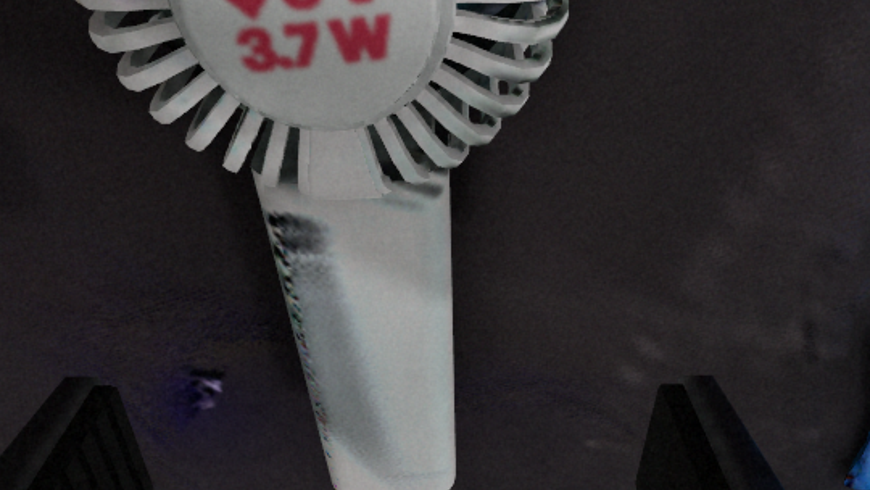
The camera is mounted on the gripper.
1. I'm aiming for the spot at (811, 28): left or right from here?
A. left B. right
B
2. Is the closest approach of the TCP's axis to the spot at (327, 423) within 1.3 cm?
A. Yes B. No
B
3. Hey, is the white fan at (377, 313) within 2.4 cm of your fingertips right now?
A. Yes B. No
A
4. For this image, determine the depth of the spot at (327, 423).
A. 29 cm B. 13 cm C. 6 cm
B
